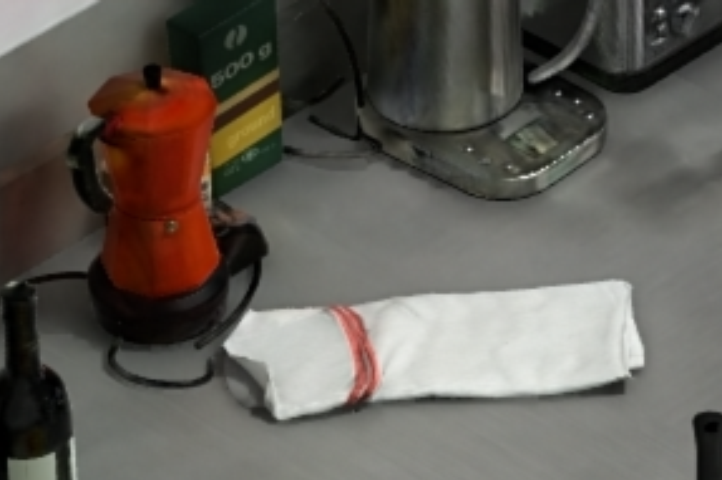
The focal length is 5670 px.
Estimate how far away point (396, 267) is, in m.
5.042
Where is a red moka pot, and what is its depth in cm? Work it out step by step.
Position in the image: (159, 129)
Edge pixels: (142, 70), (142, 294)
Size in the image = 294 - 70 = 224 px
True size ~ 19.8 cm
Distance from the camera = focal length * true size / size in the image = 5670 * 19.8 / 224 = 501.2 cm
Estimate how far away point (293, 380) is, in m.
4.901
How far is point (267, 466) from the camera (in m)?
4.830
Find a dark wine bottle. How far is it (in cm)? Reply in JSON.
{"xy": [31, 446], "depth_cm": 458.8}
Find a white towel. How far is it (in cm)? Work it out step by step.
Position in the image: (275, 350)
Edge pixels: (224, 368), (636, 331)
Size in the image = sqrt((636 - 224)**2 + (368 - 331)**2) = 414 px
True size ~ 36.0 cm
Distance from the camera = focal length * true size / size in the image = 5670 * 36.0 / 414 = 493.0 cm
